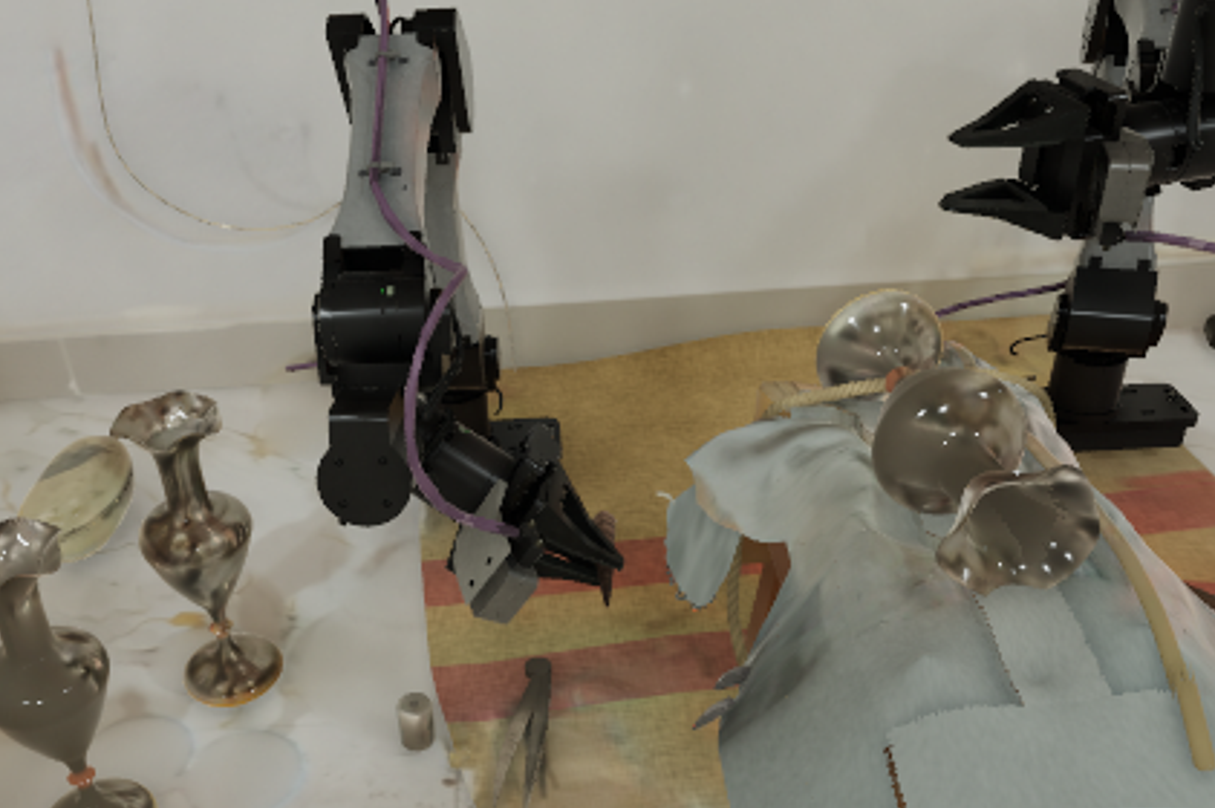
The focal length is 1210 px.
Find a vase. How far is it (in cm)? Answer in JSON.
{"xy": [956, 451], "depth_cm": 66.1}
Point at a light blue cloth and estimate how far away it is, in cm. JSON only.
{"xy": [1164, 711], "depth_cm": 56.5}
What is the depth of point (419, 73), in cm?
82.1
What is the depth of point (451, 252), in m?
1.005
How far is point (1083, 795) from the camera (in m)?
0.543
